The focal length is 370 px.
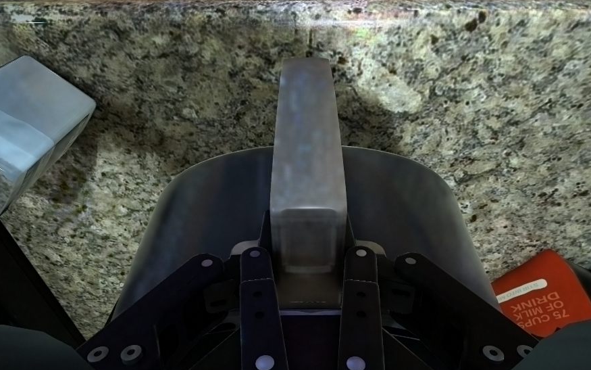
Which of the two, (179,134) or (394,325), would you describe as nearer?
(394,325)

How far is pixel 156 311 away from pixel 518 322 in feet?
1.49

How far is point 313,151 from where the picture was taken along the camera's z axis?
0.15 m

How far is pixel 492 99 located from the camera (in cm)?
34.5

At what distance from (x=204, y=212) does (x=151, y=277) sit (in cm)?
4.9

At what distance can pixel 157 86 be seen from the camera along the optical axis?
0.36 m

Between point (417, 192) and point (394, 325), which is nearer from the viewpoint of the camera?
point (394, 325)

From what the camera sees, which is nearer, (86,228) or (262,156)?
(262,156)

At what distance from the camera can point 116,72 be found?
353 mm

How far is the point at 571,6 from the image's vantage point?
302mm

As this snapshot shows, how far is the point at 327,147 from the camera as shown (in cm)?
15.6

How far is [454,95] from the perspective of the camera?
346 millimetres

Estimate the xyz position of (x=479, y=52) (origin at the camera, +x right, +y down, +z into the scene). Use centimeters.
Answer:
(16.0, -11.5, 32.1)

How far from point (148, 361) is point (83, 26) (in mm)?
331

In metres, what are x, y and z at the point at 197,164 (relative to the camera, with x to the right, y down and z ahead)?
(-0.073, -0.015, 0.275)

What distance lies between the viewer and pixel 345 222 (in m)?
0.14

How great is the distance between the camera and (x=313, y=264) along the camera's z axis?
15.5cm

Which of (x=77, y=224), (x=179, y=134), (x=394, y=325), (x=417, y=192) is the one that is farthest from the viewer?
(x=77, y=224)

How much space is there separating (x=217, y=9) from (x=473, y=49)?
0.22 meters

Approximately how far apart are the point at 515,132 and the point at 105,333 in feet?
1.27

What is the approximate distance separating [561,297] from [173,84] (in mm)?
481

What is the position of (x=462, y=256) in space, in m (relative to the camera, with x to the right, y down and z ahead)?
(0.100, 0.043, 0.217)

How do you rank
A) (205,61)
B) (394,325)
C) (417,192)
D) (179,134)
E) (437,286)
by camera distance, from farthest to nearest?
(179,134) > (205,61) > (417,192) > (394,325) > (437,286)
